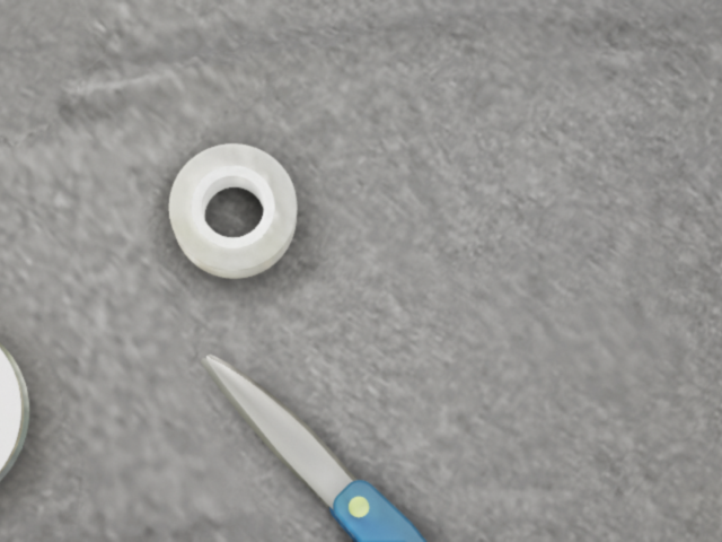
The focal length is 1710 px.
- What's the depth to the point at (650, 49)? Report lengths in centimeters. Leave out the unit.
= 75.1
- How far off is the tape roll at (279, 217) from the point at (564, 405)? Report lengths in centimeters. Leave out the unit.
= 14.7
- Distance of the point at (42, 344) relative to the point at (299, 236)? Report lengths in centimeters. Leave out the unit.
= 11.9
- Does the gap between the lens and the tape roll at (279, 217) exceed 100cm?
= no
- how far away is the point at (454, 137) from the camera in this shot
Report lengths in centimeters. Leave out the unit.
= 74.4
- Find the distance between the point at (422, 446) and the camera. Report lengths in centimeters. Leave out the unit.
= 72.7
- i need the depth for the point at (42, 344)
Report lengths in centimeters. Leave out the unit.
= 72.4
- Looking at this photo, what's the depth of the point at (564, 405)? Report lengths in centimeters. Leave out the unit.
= 73.2
